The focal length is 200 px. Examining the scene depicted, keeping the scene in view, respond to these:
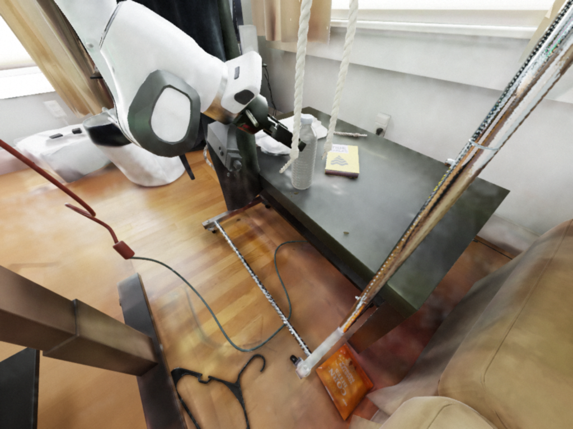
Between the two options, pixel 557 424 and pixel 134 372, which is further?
pixel 134 372

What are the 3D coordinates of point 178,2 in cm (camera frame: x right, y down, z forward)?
(-19.9, -39.2, 36.9)

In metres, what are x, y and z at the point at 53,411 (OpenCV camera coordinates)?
(-0.686, 0.584, 0.590)

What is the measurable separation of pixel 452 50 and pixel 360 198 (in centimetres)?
78.9

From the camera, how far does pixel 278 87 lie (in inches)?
68.26

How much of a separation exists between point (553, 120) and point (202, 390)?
1.507m

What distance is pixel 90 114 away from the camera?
1533 millimetres

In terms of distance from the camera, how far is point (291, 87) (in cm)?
161.7

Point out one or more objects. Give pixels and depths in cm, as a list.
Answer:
- hanger [177, 373]: 64.7 cm
- metal clothes stand [560, 31]: 12.8 cm
- snack packet [355, 382]: 61.7 cm
- yellow book [346, 167]: 64.6 cm
- white rope [294, 153]: 35.5 cm

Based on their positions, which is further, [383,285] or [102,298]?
[102,298]

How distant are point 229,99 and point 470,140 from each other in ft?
1.037

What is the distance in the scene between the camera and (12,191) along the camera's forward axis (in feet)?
4.224

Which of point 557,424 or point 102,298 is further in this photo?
point 102,298

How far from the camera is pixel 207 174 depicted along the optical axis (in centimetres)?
142.7

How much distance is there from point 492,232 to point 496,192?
57.9 cm

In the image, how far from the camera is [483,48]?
0.734 m

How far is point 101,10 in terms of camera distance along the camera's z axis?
0.272 metres

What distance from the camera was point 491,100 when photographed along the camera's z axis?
2.651 ft
